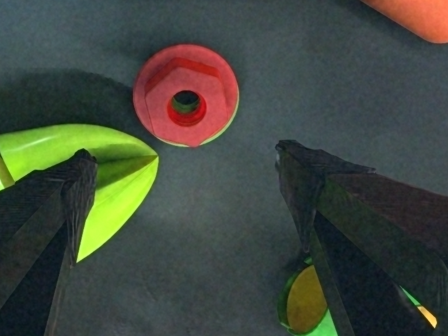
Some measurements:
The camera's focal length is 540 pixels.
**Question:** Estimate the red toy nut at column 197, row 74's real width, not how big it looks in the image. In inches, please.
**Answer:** 1.3

